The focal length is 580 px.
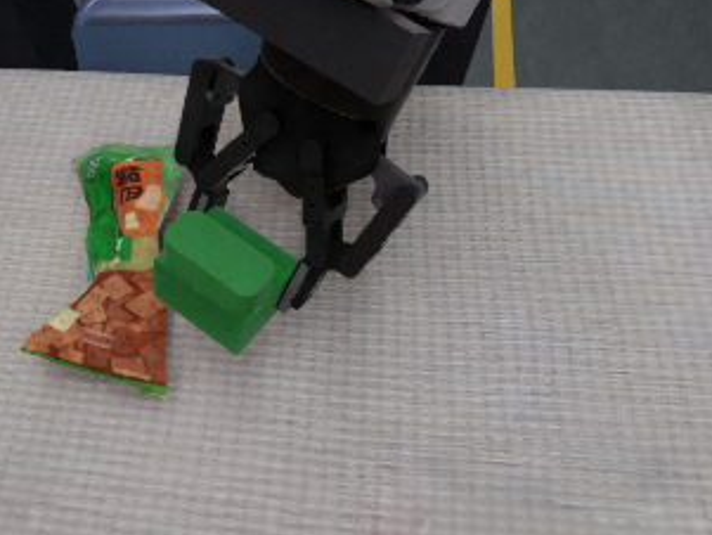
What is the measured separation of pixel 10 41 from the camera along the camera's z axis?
644 millimetres

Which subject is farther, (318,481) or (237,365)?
(237,365)

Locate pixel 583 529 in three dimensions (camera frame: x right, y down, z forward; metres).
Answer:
(0.135, 0.159, 0.370)

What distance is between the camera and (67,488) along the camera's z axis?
343 mm

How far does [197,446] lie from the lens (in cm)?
36.7

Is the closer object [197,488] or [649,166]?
[197,488]

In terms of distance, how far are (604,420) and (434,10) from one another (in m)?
0.290

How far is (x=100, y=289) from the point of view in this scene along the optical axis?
372 millimetres

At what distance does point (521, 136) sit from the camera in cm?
51.8

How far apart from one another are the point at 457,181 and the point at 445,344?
140mm

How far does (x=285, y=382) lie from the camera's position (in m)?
0.395

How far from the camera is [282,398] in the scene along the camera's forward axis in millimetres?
390

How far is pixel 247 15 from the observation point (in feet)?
0.710

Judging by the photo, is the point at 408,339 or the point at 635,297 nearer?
the point at 408,339

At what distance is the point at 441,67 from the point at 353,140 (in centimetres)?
44.0

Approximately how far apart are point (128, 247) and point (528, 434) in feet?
0.963

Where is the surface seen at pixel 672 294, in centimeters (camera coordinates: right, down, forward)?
(22.1, 2.2, 46.0)

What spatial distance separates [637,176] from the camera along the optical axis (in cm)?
50.8

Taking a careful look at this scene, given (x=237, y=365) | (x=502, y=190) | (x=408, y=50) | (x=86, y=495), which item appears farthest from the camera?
(x=502, y=190)

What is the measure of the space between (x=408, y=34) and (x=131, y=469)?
304 millimetres

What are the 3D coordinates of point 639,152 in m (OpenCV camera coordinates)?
(0.221, -0.089, 0.520)

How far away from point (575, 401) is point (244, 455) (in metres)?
0.222

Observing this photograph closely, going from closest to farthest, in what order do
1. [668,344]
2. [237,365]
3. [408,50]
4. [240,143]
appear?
[408,50] → [240,143] → [237,365] → [668,344]
